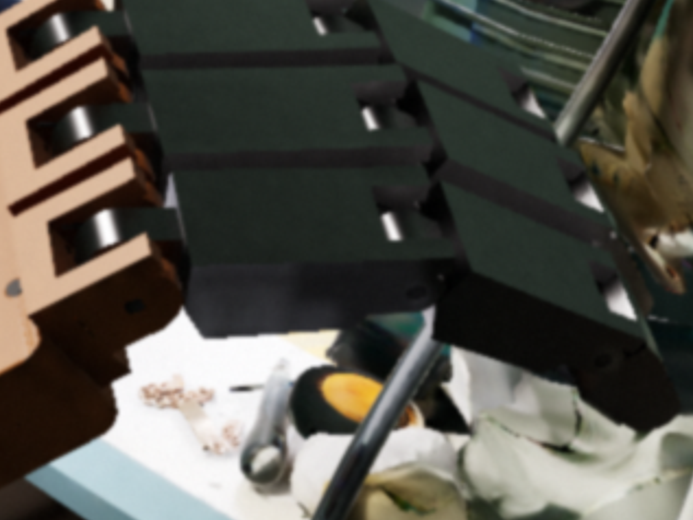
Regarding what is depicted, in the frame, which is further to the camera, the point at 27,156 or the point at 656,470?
the point at 656,470

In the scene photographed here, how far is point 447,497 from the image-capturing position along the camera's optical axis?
90.0cm

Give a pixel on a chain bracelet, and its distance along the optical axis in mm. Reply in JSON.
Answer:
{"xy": [197, 411], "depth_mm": 1019}

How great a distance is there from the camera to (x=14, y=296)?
442 millimetres

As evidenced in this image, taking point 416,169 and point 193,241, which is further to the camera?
point 416,169

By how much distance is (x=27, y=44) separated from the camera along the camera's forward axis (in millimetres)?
496

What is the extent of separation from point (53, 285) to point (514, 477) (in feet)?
1.68

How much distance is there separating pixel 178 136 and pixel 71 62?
3.7cm

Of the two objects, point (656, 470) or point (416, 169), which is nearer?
point (416, 169)

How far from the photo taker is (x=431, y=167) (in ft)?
1.58

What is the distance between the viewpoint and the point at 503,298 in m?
0.46

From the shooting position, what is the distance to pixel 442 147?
481 millimetres

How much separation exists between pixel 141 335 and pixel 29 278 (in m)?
0.03

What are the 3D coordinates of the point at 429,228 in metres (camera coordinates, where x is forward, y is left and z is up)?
(0.462, -0.020, 0.008)

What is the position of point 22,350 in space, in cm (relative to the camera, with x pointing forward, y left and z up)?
(43.0, 7.3, -2.0)

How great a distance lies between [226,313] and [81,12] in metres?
0.10

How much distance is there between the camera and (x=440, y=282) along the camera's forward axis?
1.482 feet

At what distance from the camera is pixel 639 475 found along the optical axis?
89.0 centimetres
